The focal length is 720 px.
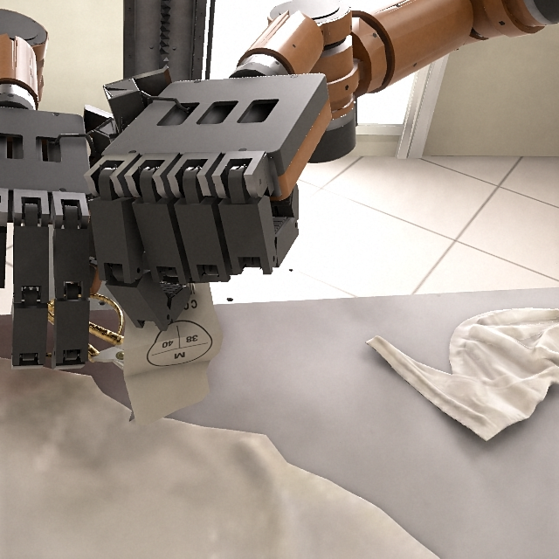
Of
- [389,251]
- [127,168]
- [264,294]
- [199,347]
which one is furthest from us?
[389,251]

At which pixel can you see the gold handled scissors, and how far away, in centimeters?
(115, 356), 61.6 centimeters

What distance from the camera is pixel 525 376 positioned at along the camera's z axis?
769 millimetres

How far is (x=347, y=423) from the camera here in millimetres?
693

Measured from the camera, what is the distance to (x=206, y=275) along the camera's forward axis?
1.617 feet

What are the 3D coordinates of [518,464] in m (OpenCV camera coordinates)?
(0.225, 0.174, 0.678)

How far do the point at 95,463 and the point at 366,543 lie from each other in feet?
0.771

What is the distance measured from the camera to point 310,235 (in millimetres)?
2325

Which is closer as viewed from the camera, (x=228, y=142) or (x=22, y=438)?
(x=228, y=142)

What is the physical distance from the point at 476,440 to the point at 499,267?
5.601ft

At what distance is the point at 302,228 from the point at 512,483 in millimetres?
1736

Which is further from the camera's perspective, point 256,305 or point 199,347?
point 256,305

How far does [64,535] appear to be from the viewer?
55.4 centimetres

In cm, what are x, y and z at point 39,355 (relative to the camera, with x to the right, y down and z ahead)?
(-18.9, 6.0, 56.7)

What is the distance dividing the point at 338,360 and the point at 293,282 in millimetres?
650

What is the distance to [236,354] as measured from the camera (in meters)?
0.752

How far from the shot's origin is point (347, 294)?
2.089 m

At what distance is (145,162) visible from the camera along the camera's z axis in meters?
0.449
